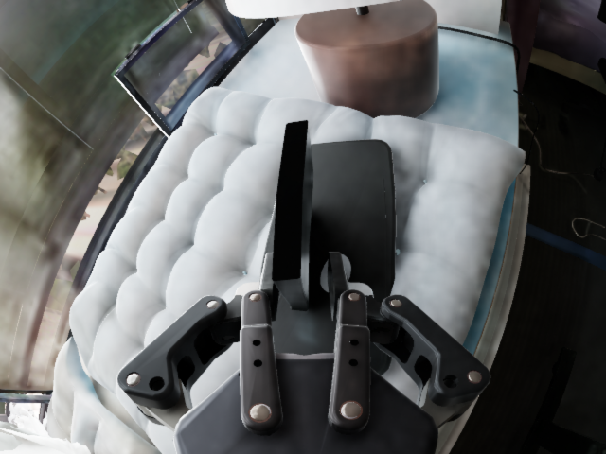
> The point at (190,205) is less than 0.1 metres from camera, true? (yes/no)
no
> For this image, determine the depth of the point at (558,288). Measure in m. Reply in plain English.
That's 0.741 metres.
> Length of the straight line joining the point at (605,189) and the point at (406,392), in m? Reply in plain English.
About 1.578 metres.
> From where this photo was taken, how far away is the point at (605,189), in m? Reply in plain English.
Around 0.755 metres.
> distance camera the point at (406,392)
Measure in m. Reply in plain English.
I'd say 0.148 metres.
